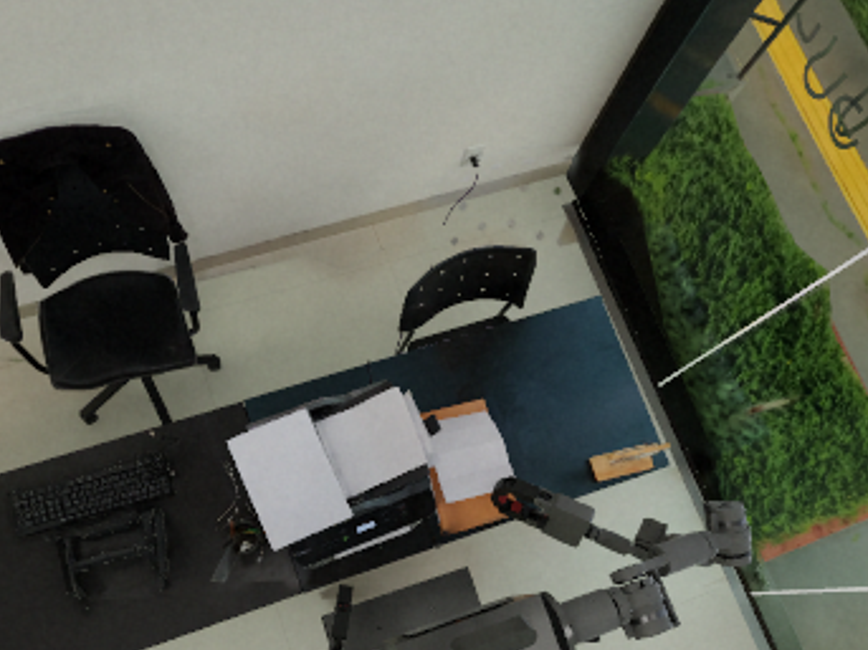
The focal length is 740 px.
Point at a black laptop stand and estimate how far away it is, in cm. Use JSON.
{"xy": [67, 547], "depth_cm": 200.9}
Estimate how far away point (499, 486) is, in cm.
203.2
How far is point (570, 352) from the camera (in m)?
2.375
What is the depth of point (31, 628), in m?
1.961
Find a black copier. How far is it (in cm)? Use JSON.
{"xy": [390, 499], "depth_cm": 191.2}
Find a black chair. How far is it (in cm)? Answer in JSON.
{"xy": [431, 292], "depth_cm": 236.2}
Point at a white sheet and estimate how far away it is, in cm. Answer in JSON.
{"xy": [385, 428], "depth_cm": 189.9}
